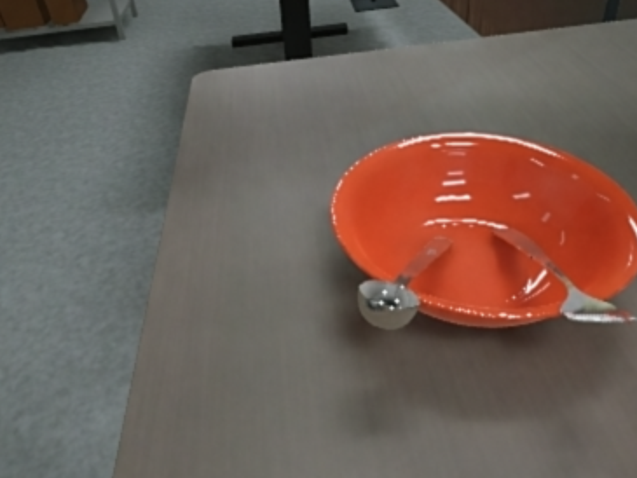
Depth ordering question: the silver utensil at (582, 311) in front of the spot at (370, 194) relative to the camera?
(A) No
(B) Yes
B
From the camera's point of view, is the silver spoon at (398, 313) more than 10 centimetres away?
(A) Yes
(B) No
A
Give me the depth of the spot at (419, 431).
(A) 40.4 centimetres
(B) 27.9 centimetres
B
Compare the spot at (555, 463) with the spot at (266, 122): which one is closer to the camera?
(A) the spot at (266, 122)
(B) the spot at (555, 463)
B
